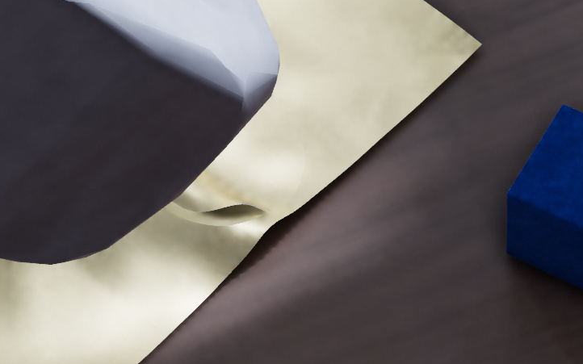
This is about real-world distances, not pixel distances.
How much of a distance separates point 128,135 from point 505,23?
263 mm

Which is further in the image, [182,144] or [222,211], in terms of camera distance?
[222,211]

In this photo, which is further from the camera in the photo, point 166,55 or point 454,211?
point 454,211

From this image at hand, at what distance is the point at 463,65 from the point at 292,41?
39mm

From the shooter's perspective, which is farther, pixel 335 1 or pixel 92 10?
pixel 335 1

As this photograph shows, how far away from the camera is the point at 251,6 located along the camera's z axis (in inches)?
9.77

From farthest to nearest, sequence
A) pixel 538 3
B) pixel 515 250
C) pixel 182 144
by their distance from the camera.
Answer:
pixel 538 3
pixel 515 250
pixel 182 144

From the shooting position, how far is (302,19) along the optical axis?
0.491 metres

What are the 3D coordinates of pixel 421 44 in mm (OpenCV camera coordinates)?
(29, -31, 484)

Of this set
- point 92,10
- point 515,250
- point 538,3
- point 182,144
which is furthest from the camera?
point 538,3

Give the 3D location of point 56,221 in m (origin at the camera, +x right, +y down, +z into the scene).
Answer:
(-0.027, 0.004, 0.244)

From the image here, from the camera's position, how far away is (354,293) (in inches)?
17.90

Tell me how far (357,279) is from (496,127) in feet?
0.158

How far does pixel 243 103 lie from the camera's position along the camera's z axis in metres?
0.238

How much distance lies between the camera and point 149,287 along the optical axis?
1.498ft

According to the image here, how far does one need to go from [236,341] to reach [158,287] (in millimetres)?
21

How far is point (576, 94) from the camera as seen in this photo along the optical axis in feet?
1.562

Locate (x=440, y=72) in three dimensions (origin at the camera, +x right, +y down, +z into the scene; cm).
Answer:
(3.3, -2.4, 48.0)

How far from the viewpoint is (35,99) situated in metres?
0.226

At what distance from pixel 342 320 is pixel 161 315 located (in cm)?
3.8

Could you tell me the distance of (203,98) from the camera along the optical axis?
0.234 metres

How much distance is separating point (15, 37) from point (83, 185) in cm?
2.7

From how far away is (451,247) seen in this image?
1.504ft
